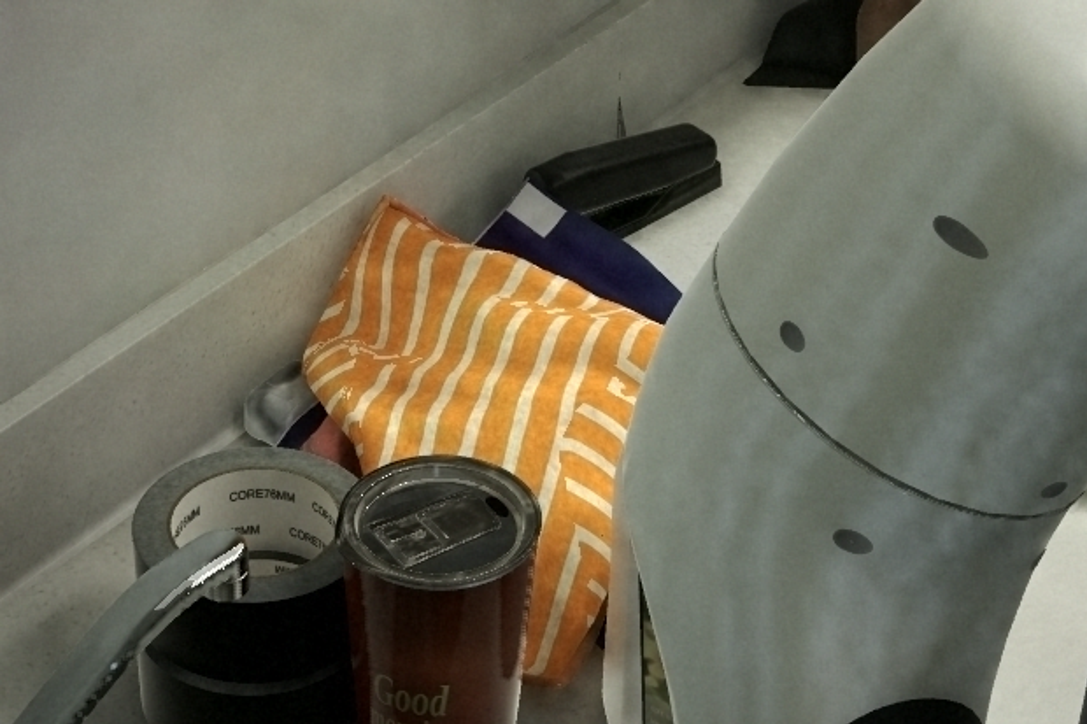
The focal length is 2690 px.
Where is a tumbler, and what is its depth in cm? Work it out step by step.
Position in the image: (405, 674)
Endpoints: (352, 672), (524, 658)
Apparent size = sqrt((524 - 352)^2 + (672 - 658)^2) = 173 px
Real size ≈ 7.7 cm
Distance from the camera = focal length * real size / apparent size = 2690 * 7.7 / 173 = 119.7 cm
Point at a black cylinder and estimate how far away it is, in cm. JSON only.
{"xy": [207, 723], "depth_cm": 123.4}
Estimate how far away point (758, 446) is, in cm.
63.2
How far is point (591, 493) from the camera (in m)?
1.331
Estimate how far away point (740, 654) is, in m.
0.647
